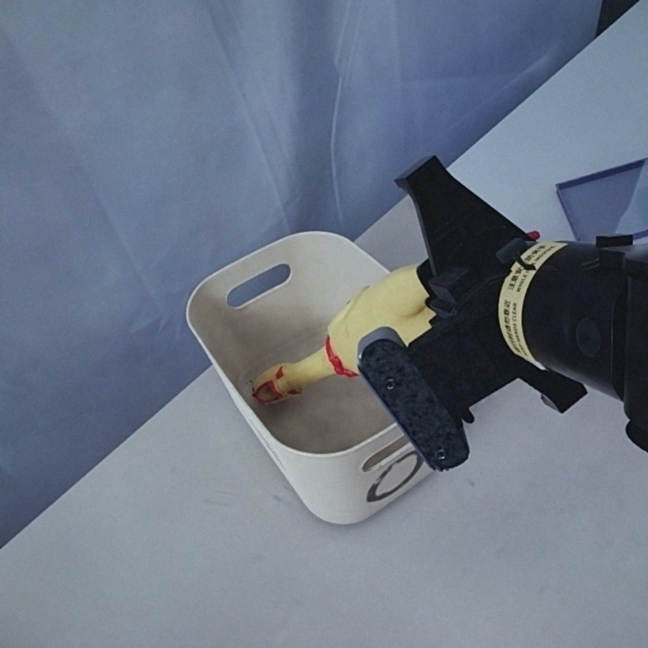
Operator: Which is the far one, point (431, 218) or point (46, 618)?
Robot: Point (46, 618)
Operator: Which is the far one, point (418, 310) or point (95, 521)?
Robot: Point (95, 521)
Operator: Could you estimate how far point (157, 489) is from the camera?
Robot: 60.0 cm
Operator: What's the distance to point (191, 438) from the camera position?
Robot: 63.6 cm
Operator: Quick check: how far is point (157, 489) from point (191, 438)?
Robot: 6.3 cm
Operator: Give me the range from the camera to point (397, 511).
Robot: 54.9 cm
